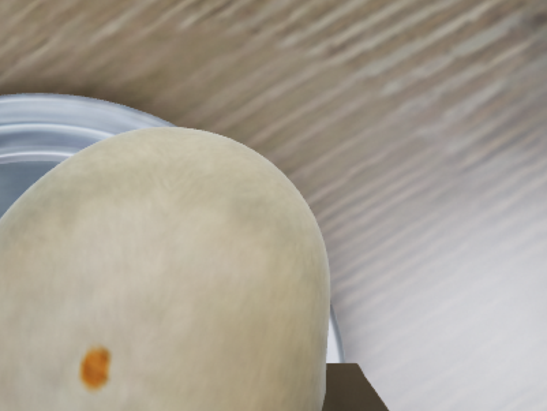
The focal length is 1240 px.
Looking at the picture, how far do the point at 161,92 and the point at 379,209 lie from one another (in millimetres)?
40

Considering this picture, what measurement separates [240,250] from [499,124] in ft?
0.369

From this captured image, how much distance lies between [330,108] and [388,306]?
3.3 centimetres

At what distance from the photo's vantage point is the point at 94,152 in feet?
0.343

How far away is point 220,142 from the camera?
10.6cm

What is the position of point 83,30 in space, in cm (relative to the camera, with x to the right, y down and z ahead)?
(-3.0, -2.8, 19.6)

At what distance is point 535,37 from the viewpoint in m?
0.201

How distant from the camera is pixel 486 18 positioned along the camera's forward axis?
20.0 cm

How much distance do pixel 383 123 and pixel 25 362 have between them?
0.114 m

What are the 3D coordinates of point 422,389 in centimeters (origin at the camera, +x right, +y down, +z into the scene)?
(2.4, 3.0, 20.5)

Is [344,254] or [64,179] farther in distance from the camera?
[344,254]

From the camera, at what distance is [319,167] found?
201 mm

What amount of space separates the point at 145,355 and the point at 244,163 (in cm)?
1.9

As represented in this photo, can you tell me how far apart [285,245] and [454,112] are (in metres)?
0.106

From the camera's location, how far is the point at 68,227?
0.099 metres

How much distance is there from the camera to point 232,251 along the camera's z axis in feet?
0.320

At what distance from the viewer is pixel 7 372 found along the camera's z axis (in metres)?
0.096

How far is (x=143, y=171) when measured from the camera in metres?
0.100

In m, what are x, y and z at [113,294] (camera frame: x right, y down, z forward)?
(-0.012, 0.007, 0.096)
